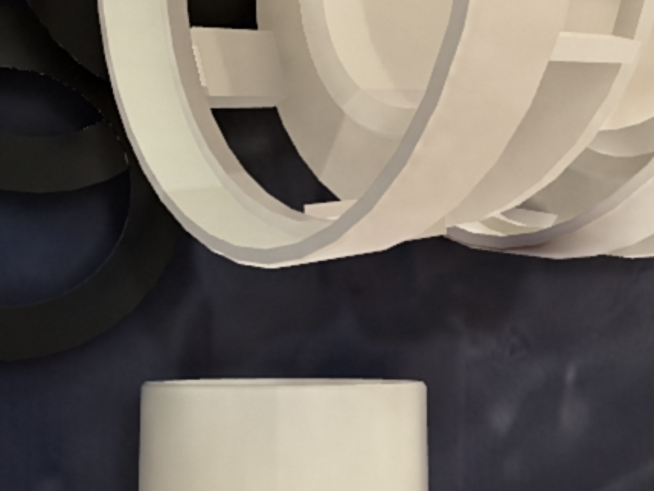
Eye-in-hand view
Distance from the stacked rubber ring seen at (83,148) to the white plastic fitting seen at (516,43)? Give it in centimetres. Tell me briefly. -> ~10 centimetres
How far is the stacked rubber ring seen at (83,148) from where the picture was taken? Give it in centimetres. Tell me briefly. -> Approximately 15 centimetres.
Report the depth value at the white plastic fitting seen at (516,43). Give it in centimetres. Answer in a sentence. -> That's 8 centimetres.
If I'm looking through this camera, how far away is the surface at (151,474)? Give it in centimetres. Tell me briefly. -> Around 13 centimetres.
Length of the straight line joining the surface at (141,284) and the surface at (462,179)? Give it in centimetres. Tell me briefly. -> Somewhere around 9 centimetres.
Say the depth of the surface at (141,284). Give it in centimetres. Answer in a sentence. -> The camera is 16 centimetres from the surface at (141,284).
